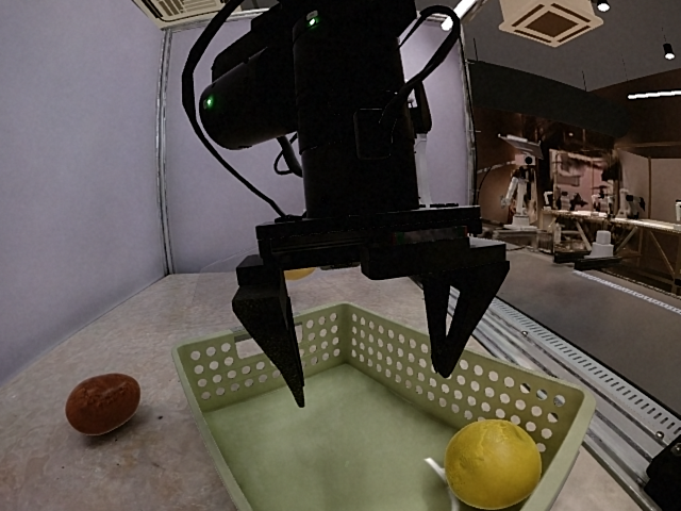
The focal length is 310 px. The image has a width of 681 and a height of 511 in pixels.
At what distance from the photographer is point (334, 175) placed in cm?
12.8

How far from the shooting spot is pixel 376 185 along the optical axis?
0.126 meters

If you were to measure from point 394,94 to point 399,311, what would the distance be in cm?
47.3

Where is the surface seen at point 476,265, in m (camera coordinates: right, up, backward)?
(0.062, -0.005, -0.133)

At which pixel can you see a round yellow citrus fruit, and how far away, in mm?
[483, 451], 152 mm

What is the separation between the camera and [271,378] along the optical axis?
1.045 ft

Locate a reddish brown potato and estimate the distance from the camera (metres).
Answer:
(88, 410), 0.194 metres

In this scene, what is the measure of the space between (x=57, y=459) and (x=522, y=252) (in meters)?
1.276

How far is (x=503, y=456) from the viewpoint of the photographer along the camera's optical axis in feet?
0.475

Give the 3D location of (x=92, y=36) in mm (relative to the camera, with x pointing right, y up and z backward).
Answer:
(-585, 515, -434)

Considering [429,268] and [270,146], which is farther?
[270,146]

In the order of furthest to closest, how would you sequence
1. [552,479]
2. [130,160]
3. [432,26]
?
[432,26], [130,160], [552,479]

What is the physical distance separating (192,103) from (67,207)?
577 mm

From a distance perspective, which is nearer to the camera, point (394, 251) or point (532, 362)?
point (394, 251)

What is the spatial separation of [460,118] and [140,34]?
1.078 m

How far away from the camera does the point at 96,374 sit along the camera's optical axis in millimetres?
317

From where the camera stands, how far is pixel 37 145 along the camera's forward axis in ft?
1.173

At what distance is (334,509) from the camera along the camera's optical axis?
164 millimetres

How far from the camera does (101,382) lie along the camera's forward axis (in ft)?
0.719
